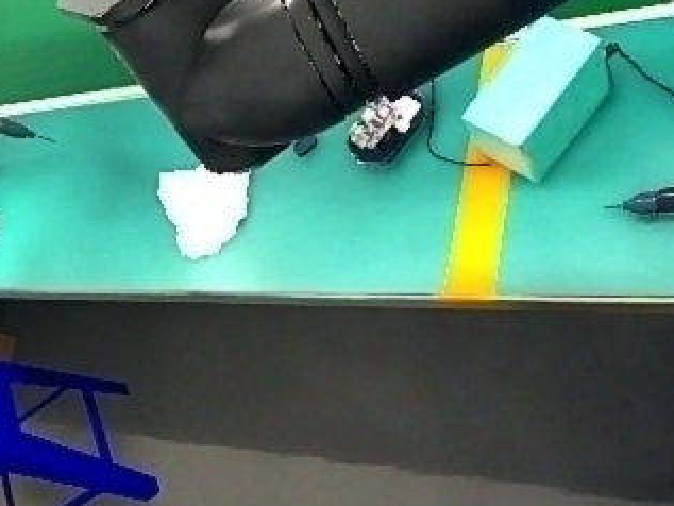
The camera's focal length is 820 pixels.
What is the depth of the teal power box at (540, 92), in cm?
101.1
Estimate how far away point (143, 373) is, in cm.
218.1
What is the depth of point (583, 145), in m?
1.005
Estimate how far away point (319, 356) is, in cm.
193.7
